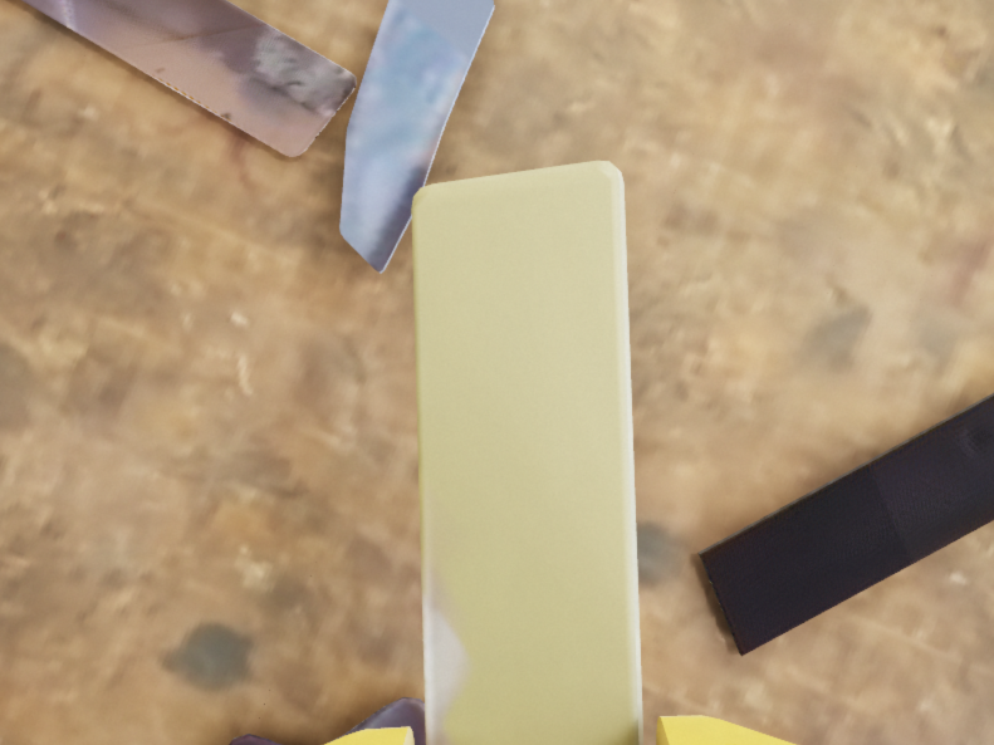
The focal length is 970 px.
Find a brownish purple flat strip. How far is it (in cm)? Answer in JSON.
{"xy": [166, 6], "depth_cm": 14.0}
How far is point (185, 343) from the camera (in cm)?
14.0
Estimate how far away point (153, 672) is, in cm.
13.8
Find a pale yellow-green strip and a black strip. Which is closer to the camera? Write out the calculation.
Pale yellow-green strip: pixel (538, 457), depth ~ 8.6 cm
Black strip: pixel (865, 500), depth ~ 13.5 cm
Depths: 8.6 < 13.5
Closer to the camera: pale yellow-green strip
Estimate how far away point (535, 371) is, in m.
0.087
